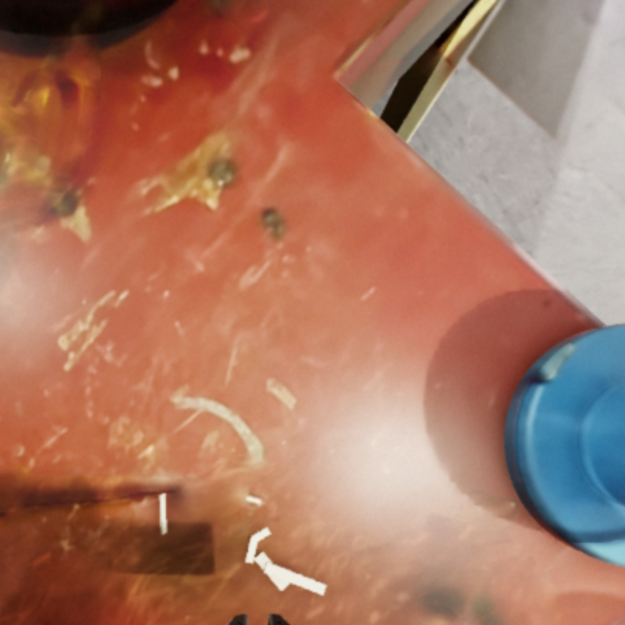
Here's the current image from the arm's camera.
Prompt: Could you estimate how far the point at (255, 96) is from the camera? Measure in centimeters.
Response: I'd say 22.3 centimeters.

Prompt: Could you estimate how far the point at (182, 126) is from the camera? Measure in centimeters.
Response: I'd say 20.7 centimeters.

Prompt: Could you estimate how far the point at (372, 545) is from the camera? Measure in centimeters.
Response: I'd say 16.6 centimeters.

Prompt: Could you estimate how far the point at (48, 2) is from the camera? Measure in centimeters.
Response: I'd say 20.9 centimeters.

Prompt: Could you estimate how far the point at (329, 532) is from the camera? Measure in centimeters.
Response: I'd say 16.2 centimeters.

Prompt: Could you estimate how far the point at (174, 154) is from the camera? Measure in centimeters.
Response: I'd say 20.1 centimeters.

